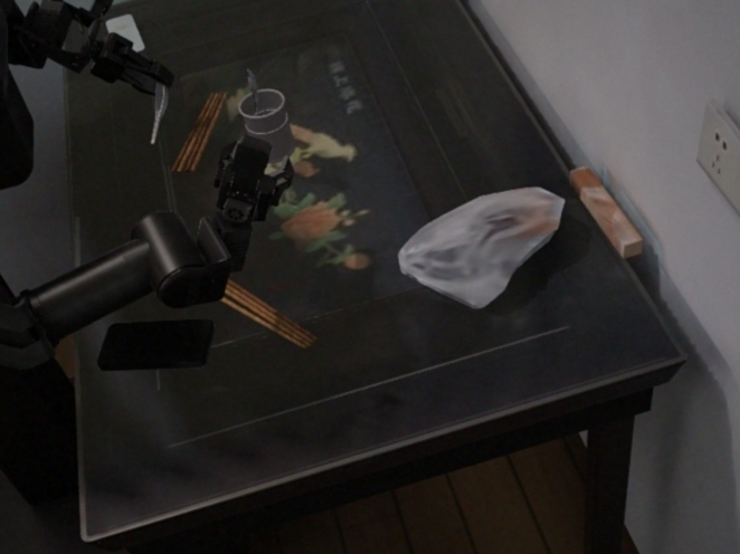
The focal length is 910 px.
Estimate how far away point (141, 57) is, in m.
1.64
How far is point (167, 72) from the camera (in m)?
1.68
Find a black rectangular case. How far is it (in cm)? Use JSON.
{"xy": [183, 349], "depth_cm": 137.4}
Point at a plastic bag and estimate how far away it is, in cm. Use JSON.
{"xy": [443, 250], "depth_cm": 140.7}
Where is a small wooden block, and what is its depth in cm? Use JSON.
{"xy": [604, 208], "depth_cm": 142.4}
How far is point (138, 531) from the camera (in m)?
1.21
